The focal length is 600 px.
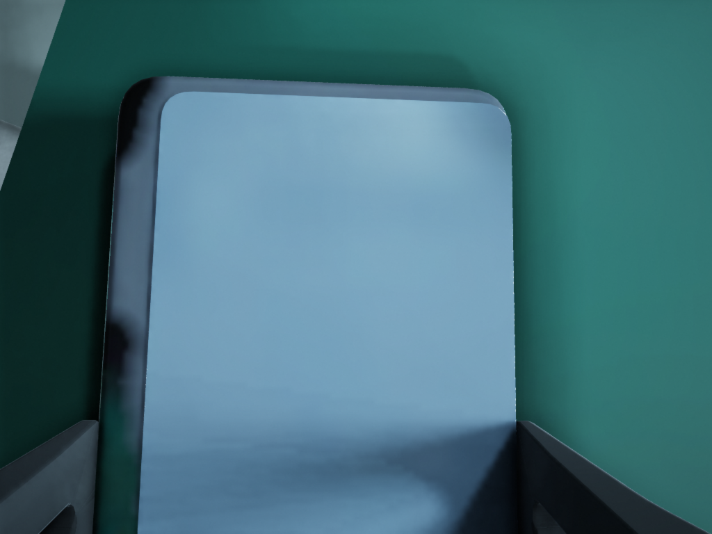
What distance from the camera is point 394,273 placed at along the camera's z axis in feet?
0.372

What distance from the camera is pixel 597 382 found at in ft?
0.433

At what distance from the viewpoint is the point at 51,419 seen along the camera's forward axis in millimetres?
124

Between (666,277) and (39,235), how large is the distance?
0.453 ft

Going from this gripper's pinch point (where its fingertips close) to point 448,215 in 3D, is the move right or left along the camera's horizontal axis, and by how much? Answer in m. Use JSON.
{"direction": "right", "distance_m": 0.026}

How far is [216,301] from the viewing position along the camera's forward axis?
0.111m

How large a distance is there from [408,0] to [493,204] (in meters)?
0.056

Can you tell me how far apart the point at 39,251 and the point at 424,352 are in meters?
0.084

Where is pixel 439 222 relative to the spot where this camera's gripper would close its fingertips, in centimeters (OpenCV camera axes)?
(2.5, -4.2, 0.1)

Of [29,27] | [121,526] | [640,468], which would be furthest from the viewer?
[29,27]

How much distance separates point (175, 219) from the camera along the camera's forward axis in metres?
0.112

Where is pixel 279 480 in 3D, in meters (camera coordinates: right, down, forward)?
(-0.014, 0.038, 0.108)

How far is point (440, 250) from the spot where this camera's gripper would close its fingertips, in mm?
45

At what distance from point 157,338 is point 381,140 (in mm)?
56

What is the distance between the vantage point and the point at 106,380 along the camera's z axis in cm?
10.9

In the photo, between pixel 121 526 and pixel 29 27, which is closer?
pixel 121 526

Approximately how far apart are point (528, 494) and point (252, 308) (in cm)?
5.9

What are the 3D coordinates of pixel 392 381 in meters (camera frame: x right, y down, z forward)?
(0.007, 0.021, 0.111)

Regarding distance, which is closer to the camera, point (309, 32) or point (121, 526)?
point (121, 526)

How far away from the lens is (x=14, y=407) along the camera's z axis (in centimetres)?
12.4

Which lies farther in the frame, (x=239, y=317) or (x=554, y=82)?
(x=554, y=82)

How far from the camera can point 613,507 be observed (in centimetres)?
7.8

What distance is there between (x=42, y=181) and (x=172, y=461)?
6.8 centimetres

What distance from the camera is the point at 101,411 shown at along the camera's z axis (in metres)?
0.108

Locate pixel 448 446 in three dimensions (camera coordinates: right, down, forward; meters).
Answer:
(0.017, 0.033, 0.110)

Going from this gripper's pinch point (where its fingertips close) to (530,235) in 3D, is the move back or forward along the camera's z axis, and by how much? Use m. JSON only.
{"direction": "forward", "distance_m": 0.021}

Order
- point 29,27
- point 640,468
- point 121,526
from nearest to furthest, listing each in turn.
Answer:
point 121,526 < point 640,468 < point 29,27
